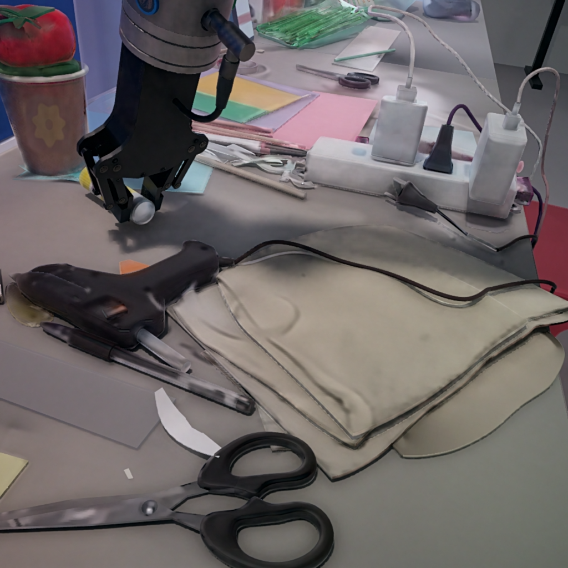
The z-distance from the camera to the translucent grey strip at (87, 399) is 27.0cm.
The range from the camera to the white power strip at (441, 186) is 48.1cm.
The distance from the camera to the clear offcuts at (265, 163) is 52.8cm.
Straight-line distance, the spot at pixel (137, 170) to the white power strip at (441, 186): 27.5cm.
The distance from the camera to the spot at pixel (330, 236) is 41.3cm.
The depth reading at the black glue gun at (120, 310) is 30.5cm.
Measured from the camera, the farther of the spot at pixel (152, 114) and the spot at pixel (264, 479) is the spot at pixel (152, 114).
